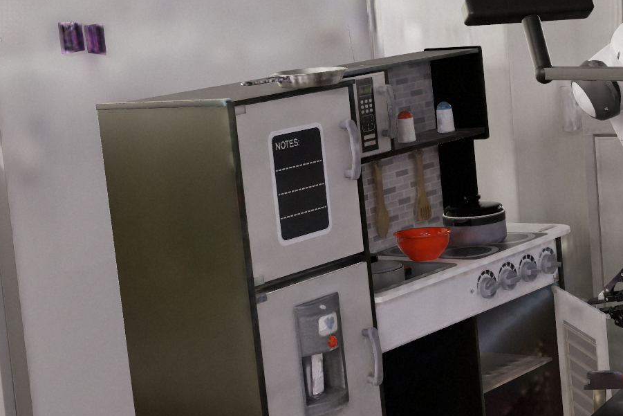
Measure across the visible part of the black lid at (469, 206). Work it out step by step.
True span ≈ 10.9 cm
Opposite edges: (444, 209), (500, 203)
Span in the image = √((500 − 444)² + (209 − 203)²) = 56 px
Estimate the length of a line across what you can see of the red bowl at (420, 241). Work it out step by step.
True span ≈ 9.3 cm
Opposite edges: (397, 243), (447, 243)
Span in the image = 447 − 397 = 50 px
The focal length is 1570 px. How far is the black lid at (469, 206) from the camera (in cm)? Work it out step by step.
Depth = focal length × true span / span in the image = 1570 × 10.9 / 56 = 305.6 cm
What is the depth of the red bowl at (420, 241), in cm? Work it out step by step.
Depth = focal length × true span / span in the image = 1570 × 9.3 / 50 = 292.0 cm
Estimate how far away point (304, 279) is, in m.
2.498
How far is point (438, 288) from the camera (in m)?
2.793
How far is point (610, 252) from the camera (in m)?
3.411
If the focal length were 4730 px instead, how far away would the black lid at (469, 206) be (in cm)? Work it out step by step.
Depth = focal length × true span / span in the image = 4730 × 10.9 / 56 = 920.7 cm
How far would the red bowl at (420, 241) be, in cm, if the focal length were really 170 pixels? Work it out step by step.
Depth = focal length × true span / span in the image = 170 × 9.3 / 50 = 31.6 cm
